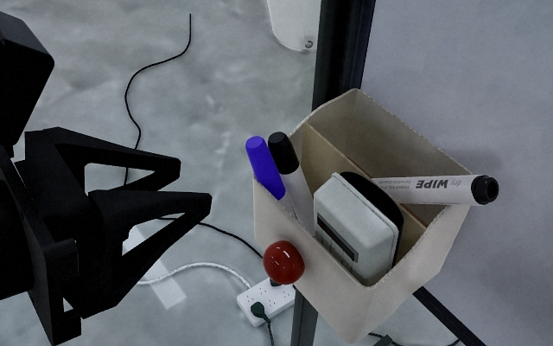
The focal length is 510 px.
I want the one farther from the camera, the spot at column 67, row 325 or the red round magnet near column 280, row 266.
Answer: the red round magnet near column 280, row 266
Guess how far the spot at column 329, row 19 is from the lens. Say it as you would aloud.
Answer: three hundred fifty-four millimetres
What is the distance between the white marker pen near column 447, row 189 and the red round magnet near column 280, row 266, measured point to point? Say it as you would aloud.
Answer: one hundred seventeen millimetres
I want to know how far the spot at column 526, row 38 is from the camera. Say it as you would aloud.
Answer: two hundred fifty-five millimetres
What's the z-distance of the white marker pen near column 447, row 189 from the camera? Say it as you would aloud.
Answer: two hundred ninety-three millimetres
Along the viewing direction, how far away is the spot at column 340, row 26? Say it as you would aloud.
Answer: three hundred fifty-five millimetres
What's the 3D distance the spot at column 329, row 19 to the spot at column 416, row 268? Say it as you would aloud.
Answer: one hundred eighty-one millimetres
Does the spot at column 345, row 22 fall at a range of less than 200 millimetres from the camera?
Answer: no
